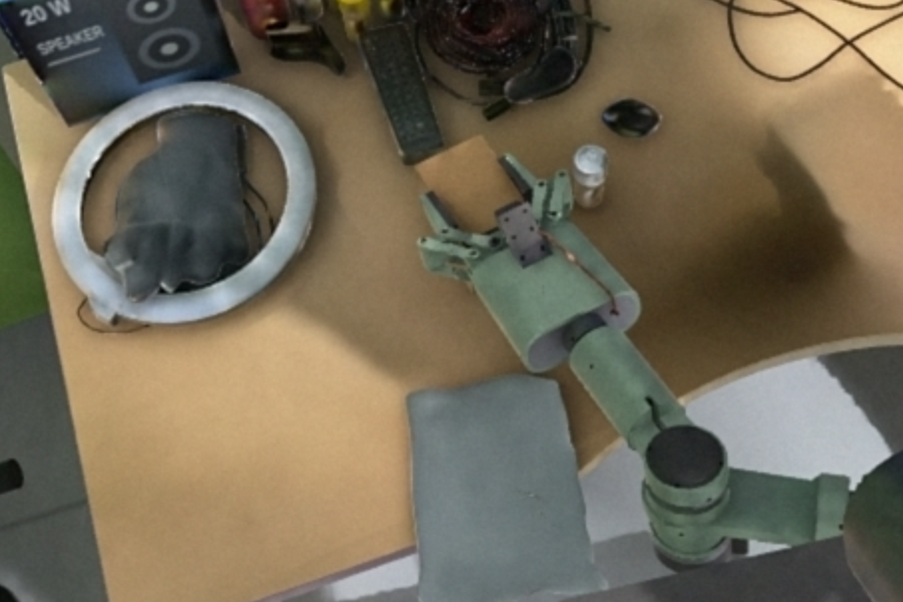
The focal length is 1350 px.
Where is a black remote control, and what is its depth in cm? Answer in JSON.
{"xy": [391, 60], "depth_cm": 131.8}
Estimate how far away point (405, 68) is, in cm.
131.1
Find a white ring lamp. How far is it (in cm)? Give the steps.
Position in the image: (106, 130)
Edge pixels: (56, 244), (312, 165)
Size in pixels = √((312 - 56)² + (244 - 165)²) = 268 px
Real size ≈ 24.8 cm
Distance from the camera = focal length × real size / size in pixels = 1350 × 24.8 / 268 = 124.9 cm
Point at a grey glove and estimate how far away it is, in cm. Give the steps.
Position in the image: (196, 178)
Edge pixels: (115, 212), (242, 196)
Size in pixels = √((242 - 115)² + (212 - 196)²) = 128 px
Real size ≈ 12.1 cm
Distance from the camera = focal length × real size / size in pixels = 1350 × 12.1 / 128 = 127.6 cm
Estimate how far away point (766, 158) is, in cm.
123.8
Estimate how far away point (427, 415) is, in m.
1.131
